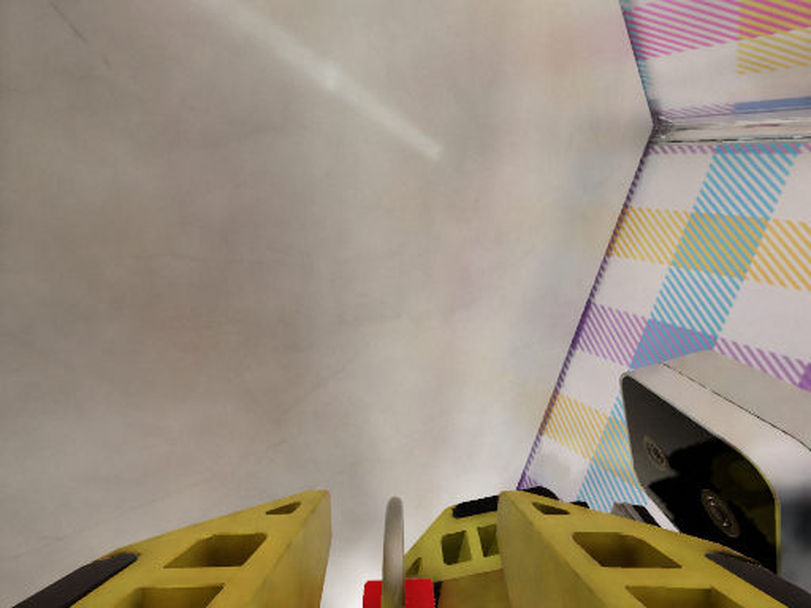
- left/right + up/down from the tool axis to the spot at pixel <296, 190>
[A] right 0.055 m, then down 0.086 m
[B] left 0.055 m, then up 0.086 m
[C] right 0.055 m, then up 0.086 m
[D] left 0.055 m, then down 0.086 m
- B
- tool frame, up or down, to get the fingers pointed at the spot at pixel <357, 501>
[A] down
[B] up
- A
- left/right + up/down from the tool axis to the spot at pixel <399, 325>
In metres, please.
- left 0.006 m, then up 0.001 m
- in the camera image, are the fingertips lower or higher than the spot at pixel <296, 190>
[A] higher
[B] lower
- B
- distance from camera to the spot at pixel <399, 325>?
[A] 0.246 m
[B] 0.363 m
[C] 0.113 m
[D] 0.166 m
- A
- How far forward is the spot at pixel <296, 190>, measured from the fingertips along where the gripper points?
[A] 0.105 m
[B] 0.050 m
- A
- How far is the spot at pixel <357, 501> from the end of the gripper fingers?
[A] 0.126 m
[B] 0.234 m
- B
